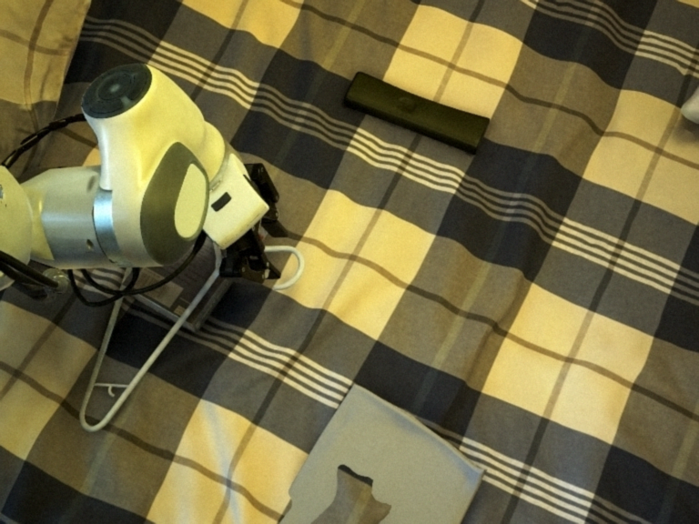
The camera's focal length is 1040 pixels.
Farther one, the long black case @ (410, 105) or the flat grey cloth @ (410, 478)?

The long black case.

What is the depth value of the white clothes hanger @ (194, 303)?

The depth is 1.21 metres.

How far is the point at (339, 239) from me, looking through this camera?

The depth is 1.28 metres.

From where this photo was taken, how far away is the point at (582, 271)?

Approximately 1.27 metres.

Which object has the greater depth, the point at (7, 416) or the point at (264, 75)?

The point at (264, 75) sits farther back.

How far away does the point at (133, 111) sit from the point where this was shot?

Estimated at 0.90 metres.

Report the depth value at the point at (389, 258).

Roughly 1.26 metres.

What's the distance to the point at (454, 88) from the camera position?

Roughly 1.37 metres from the viewpoint.

